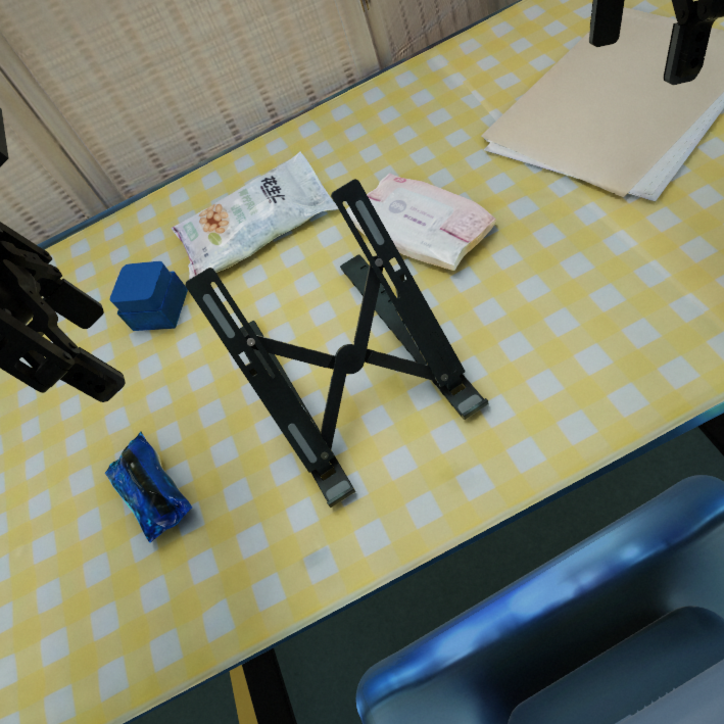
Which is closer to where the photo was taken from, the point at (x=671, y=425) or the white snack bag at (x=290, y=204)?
the point at (x=671, y=425)
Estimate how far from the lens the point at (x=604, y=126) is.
82.1 cm
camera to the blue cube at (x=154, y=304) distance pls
80.4 cm
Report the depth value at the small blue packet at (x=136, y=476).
69.1 cm
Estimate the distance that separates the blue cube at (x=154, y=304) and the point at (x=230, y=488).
25.2 cm
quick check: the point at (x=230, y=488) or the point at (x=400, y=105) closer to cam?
the point at (x=230, y=488)
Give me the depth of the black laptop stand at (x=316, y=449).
65.0 cm
